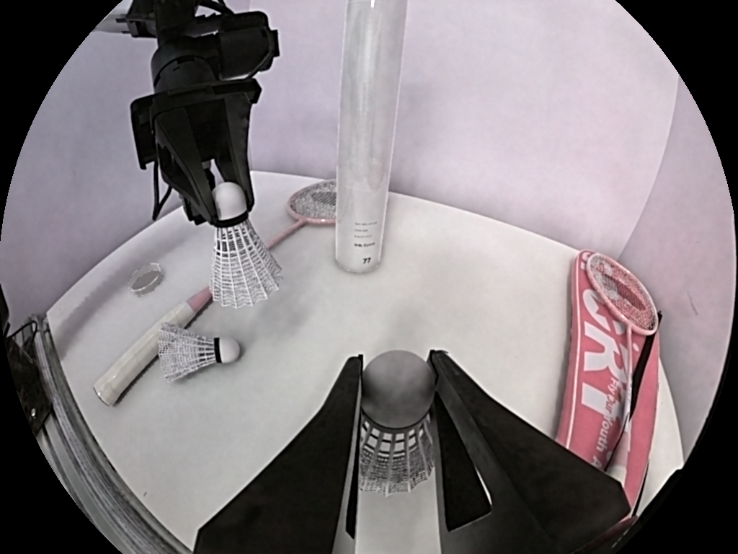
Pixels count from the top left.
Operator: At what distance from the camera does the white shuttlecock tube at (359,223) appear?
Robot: 30.5 cm
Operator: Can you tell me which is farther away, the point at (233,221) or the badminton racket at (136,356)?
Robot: The badminton racket at (136,356)
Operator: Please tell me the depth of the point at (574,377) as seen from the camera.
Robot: 20.0 cm
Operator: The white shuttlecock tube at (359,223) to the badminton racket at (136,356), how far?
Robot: 30.6 cm
